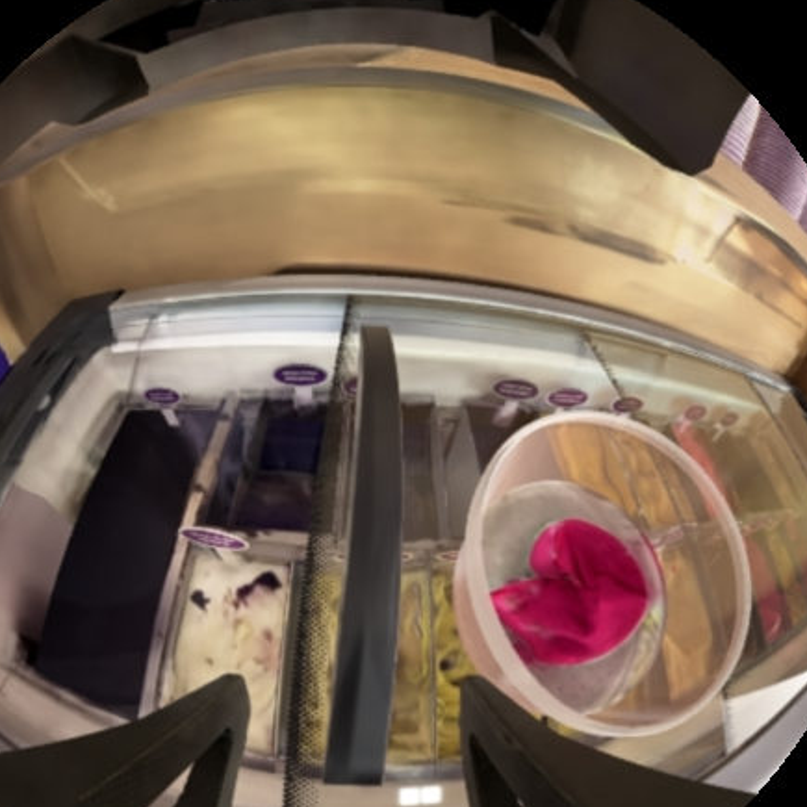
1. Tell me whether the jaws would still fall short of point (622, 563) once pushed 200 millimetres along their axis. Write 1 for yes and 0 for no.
0
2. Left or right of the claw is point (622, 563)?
Right
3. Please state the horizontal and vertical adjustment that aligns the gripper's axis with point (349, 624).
Left by 5 millimetres / down by 30 millimetres
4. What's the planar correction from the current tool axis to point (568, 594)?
Right by 117 millimetres / down by 33 millimetres
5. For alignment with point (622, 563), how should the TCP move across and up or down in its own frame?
Right by 162 millimetres / down by 23 millimetres
